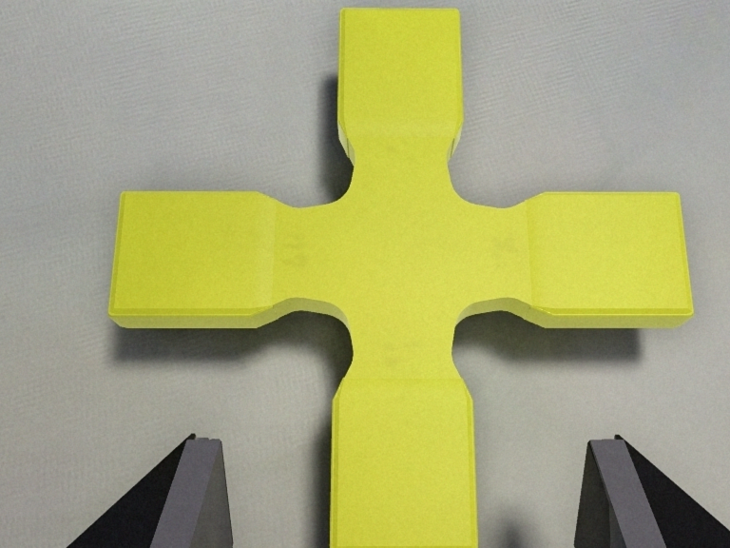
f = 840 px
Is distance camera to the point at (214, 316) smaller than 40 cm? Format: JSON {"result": true}
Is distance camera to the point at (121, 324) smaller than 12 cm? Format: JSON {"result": false}
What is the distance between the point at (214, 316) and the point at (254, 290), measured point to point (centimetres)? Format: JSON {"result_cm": 1.0}
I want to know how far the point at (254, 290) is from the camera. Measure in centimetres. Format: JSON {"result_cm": 18.4}
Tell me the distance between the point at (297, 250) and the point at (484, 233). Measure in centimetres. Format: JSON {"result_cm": 4.2}
